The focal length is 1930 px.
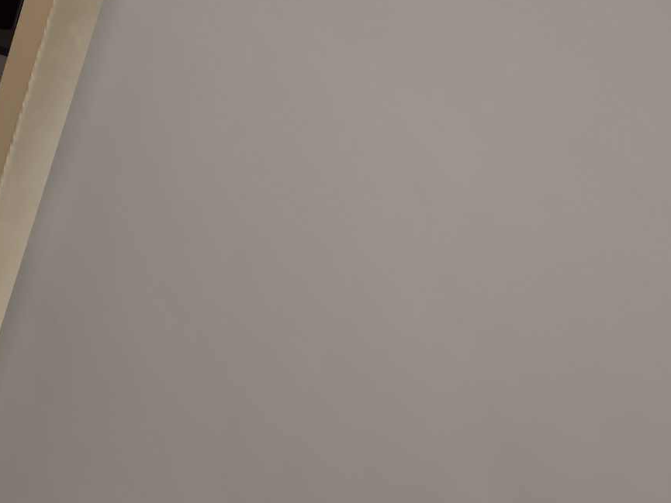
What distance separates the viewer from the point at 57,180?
568 millimetres

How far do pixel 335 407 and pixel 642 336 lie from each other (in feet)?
0.308

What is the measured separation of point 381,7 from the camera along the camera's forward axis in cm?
49.9

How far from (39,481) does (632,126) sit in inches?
8.90

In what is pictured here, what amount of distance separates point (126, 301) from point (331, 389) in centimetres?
7.3

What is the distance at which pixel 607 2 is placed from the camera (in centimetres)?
46.4

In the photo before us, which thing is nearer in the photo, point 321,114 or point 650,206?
point 650,206

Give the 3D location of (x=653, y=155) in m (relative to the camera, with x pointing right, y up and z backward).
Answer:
(0.076, 0.023, -0.462)

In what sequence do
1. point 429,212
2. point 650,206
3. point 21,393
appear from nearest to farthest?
point 650,206 < point 429,212 < point 21,393

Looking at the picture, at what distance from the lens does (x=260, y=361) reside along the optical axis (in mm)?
535

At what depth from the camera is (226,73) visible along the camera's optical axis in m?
0.529

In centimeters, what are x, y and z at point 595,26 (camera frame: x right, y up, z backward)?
(6.2, 5.4, -46.6)

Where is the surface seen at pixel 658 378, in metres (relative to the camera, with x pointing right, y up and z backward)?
(0.078, -0.031, -0.469)

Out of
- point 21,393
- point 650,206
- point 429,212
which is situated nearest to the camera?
point 650,206

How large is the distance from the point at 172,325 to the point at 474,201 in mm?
107

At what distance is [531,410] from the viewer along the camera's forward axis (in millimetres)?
490

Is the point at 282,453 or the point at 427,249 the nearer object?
the point at 427,249

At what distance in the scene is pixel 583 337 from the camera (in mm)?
479

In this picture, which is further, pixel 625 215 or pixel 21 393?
pixel 21 393

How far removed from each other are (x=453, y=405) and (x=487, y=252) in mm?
42

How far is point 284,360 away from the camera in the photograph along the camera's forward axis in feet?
1.741

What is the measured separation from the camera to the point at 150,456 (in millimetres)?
562
